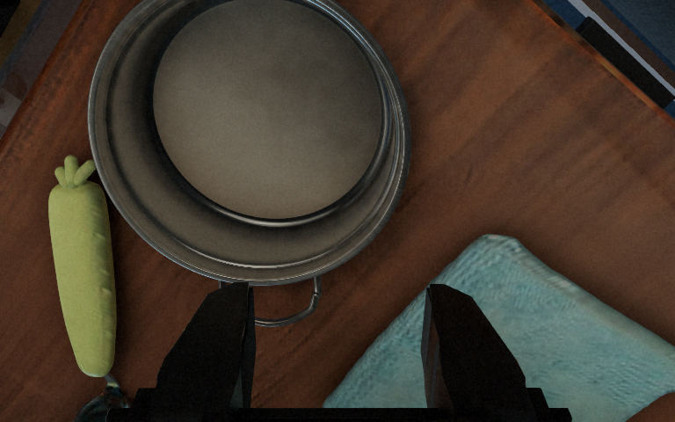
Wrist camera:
(1) What's the 3D distance the silver metal bowl seen at 193,117 to the spoon seen at 86,329, in cm?
Solution: 9.6 centimeters
(2) The silver metal bowl seen at 193,117 is how far from the camera, in cm?
Solution: 23.5 centimeters
(3) What's the as-the-crow-flies distance from the spot at 159,157 to the spot at 427,70, in cm?
Solution: 9.9 centimeters
(4) Has the spot at 389,277 got more than 20 centimeters of space between it and the camera?
Solution: Yes
(5) What depth would a depth sensor at the camera report for the spoon seen at 86,329, in cm?
Solution: 26.3 centimeters
(6) What is the distance between the spot at 389,277 and the spot at 262,14, measured point to point, in cm?
Solution: 10.6 centimeters
(7) What's the range from the camera to the spot at 120,293, in cm?
Solution: 27.2 centimeters
(8) Which lies at a shorter distance from the camera: the spot at 381,275 or the spot at 262,14?
Solution: The spot at 262,14
